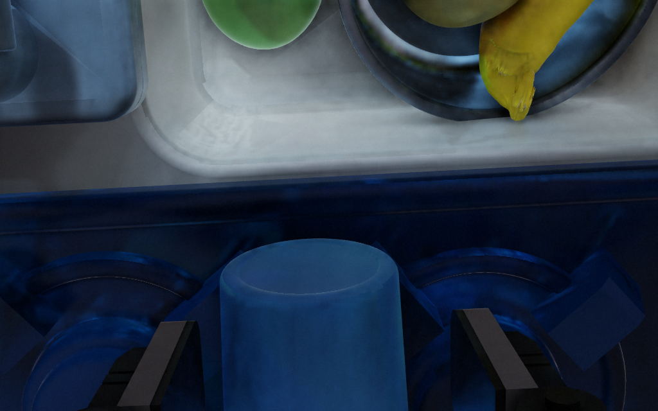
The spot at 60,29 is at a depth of 0.18 m.
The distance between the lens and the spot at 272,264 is 0.17 m.
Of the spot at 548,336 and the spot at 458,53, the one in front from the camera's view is the spot at 548,336.
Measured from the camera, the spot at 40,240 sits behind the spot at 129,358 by 0.06 m.
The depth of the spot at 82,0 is 0.18 m.
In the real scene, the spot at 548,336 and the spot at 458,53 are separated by 0.10 m, point to point.
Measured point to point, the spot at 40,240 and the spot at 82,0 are 0.06 m apart.
